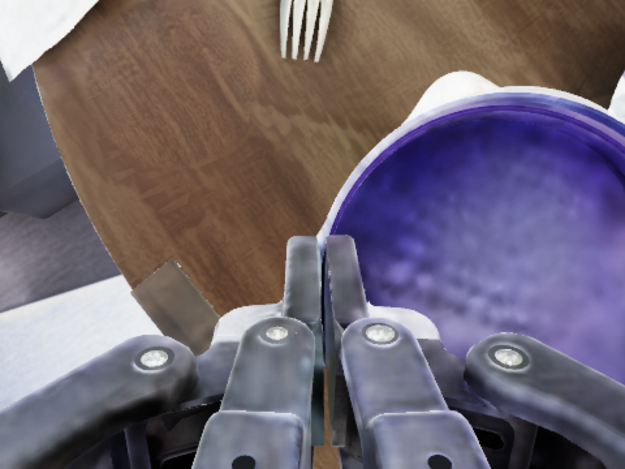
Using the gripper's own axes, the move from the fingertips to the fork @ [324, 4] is 7 mm to the right, 45 mm up and 216 mm forward.
